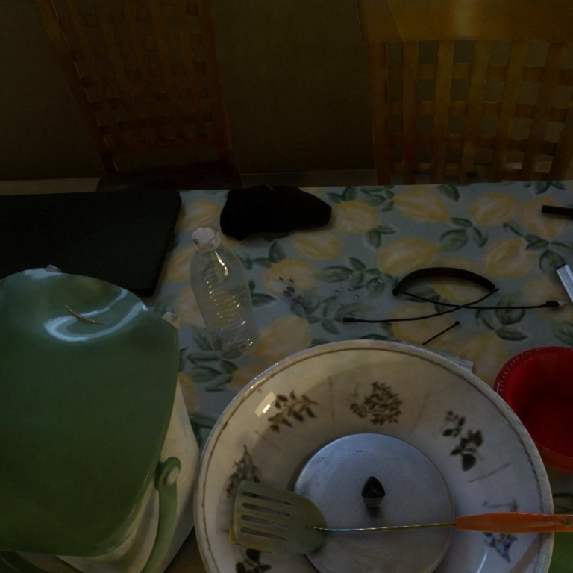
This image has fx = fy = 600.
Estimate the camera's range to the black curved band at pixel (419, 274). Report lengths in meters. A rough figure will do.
I'd estimate 0.81 meters.
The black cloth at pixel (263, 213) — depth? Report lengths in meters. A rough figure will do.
Depth: 0.90 meters.
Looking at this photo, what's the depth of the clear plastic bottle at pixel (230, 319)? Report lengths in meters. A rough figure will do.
Maybe 0.69 meters.
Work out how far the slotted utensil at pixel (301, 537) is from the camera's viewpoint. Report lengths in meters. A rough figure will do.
The slotted utensil at pixel (301, 537) sits about 0.56 meters away.
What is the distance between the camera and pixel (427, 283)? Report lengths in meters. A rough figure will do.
It's roughly 0.81 meters from the lens.
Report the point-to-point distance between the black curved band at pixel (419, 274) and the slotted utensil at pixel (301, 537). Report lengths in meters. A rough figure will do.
It's about 0.39 meters.
